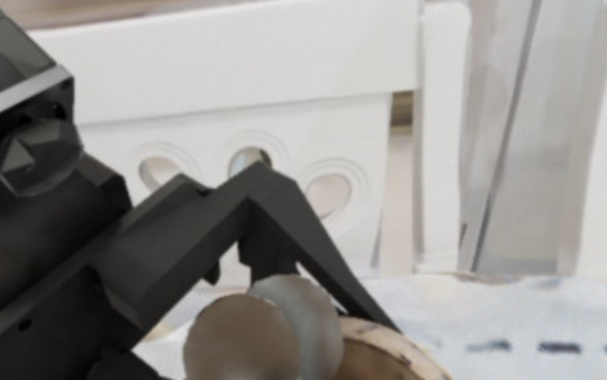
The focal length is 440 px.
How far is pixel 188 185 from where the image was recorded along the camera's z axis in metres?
0.156

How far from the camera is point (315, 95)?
0.970ft

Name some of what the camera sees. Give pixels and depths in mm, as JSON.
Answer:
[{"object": "silver spoon", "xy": [225, 359], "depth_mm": 132}]

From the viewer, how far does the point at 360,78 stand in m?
0.290

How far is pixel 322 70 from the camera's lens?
28.8 centimetres

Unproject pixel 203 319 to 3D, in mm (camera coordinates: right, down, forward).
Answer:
(-28, 37, 122)

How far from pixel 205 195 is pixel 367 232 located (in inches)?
8.30

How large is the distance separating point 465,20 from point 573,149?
0.480ft

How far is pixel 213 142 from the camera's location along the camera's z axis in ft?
1.071

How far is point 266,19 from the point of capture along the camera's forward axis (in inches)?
10.92

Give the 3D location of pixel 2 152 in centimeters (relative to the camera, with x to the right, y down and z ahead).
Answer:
(-5.6, -0.7, 8.2)

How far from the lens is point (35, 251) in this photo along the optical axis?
0.392 feet

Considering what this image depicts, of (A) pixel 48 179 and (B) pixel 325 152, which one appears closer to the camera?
(A) pixel 48 179

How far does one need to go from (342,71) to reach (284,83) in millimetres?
38

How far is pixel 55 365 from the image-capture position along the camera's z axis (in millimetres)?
140

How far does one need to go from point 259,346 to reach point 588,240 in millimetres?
317
